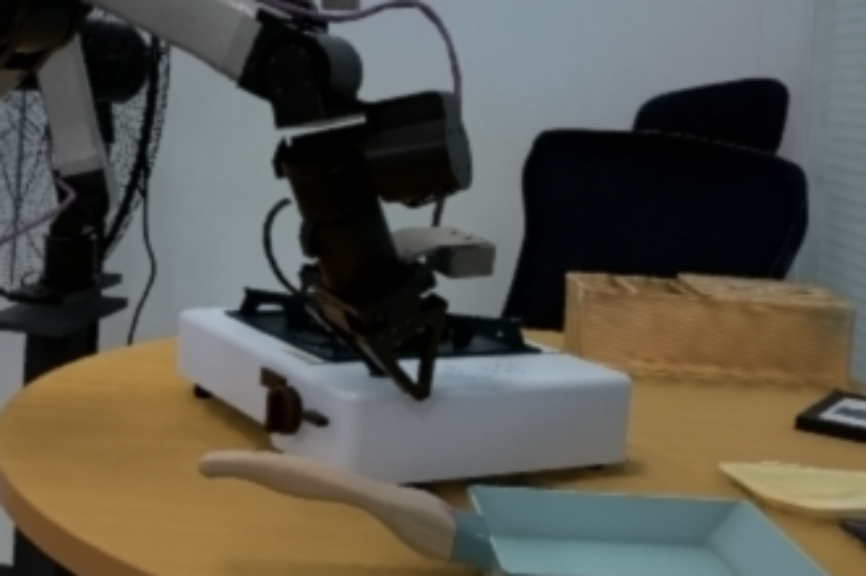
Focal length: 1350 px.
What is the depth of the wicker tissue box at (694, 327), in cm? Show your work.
True size ≈ 31.2 cm
Edges: (566, 319), (852, 338)
Size in the image = sqrt((852 - 566)^2 + (338 - 319)^2) = 287 px
Depth = focal length * true size / size in the image = 1350 * 31.2 / 287 = 146.8 cm
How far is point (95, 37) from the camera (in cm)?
222.9
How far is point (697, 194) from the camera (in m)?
2.255
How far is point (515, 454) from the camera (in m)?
1.048
